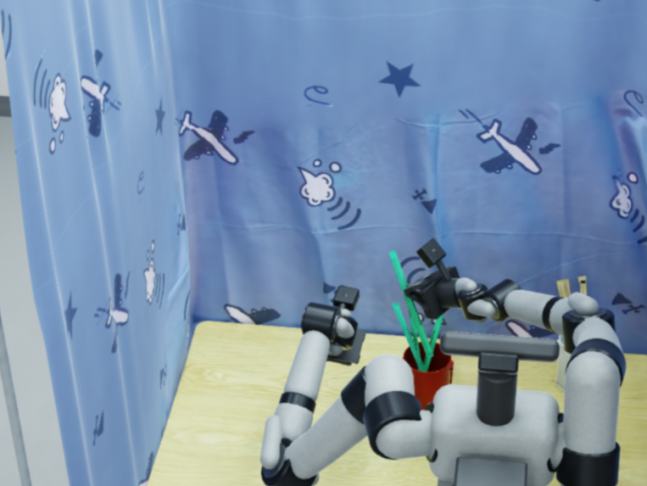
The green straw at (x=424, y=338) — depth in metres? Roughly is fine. around 3.2 meters
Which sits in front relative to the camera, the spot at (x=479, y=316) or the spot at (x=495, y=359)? the spot at (x=495, y=359)
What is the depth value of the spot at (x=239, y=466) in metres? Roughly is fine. around 3.1 meters
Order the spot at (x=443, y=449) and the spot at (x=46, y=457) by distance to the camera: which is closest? the spot at (x=443, y=449)
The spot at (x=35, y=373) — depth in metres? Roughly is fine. around 4.5 meters
